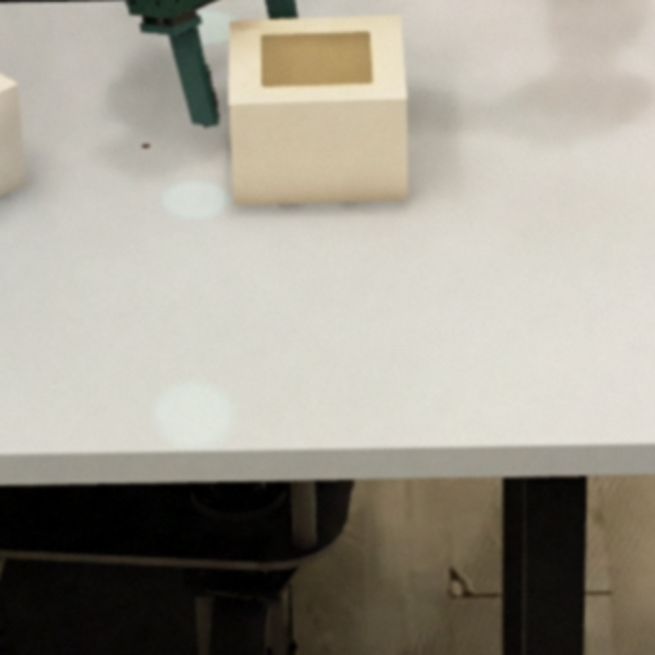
Operator: Give me the range from the camera to the point at column 618, row 603. [metres] Return JSON.
Robot: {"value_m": 3.41}
Operator: Can you tell me whether the point at column 550, row 550 or the point at column 486, row 560 is closer to the camera? Return JSON.
Robot: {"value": "point at column 550, row 550"}
Operator: What's the distance from my viewpoint to the point at column 156, row 616? [metres] Return JSON.
Robot: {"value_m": 3.37}
Operator: Quick one: depth of the point at column 65, row 539? [metres] Return JSON.
Robot: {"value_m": 3.04}
Operator: Tell me the distance between the point at column 65, row 539 and the point at column 550, row 550. [metres] Return JSON.
Robot: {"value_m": 0.80}
Operator: Measure the point at column 156, row 616 to the point at column 486, row 560, straight line. [metres] Return JSON.
Robot: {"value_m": 0.34}
